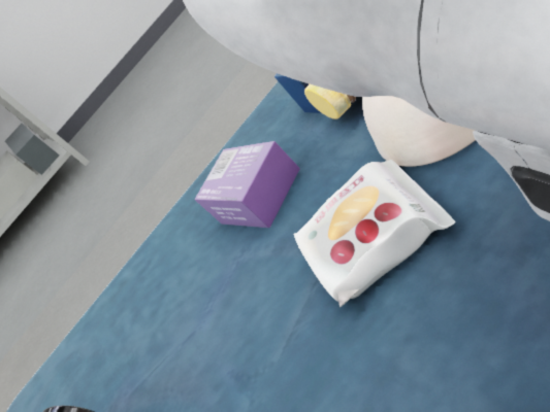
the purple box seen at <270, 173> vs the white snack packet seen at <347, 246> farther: purple box
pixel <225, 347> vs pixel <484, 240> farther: pixel <225, 347>
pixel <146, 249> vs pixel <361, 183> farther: pixel <146, 249>
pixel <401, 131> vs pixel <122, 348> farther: pixel <122, 348>
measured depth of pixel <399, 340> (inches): 15.8
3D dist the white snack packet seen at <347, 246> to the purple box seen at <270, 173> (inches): 5.8
